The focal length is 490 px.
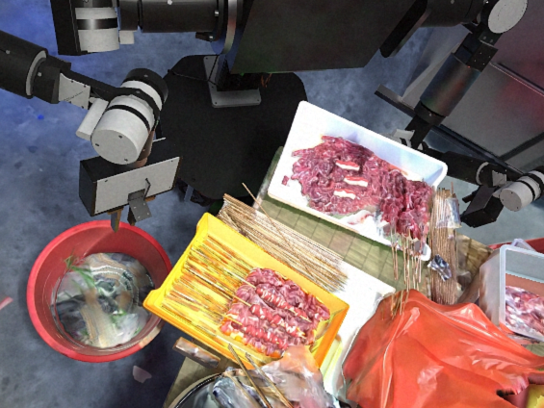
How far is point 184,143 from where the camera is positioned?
154.6cm

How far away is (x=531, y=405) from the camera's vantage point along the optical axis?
0.85 metres

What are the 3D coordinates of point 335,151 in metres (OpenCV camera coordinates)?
(0.151, -0.125, 1.162)

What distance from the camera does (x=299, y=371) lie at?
0.87m

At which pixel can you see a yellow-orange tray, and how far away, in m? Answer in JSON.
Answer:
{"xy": [193, 313], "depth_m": 0.929}

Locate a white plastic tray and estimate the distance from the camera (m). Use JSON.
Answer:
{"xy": [306, 116], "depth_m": 1.165}

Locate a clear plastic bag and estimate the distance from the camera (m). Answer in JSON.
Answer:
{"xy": [295, 386], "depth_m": 0.845}

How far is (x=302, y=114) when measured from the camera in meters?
1.16

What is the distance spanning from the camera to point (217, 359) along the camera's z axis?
87.5cm

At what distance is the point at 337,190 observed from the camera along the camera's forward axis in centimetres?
110.3

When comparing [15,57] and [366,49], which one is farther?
[366,49]

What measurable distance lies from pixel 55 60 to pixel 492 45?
38.46 inches

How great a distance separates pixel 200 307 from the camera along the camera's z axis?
92.8 cm

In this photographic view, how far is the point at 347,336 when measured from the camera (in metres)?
1.02

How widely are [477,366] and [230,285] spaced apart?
0.47 meters

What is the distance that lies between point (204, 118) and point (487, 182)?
0.88 metres

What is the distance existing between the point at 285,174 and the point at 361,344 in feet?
1.34

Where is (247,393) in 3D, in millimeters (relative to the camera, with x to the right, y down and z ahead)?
(-41, 319, 821)

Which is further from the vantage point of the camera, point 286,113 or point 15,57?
point 286,113

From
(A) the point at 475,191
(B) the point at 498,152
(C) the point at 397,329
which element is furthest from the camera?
(B) the point at 498,152
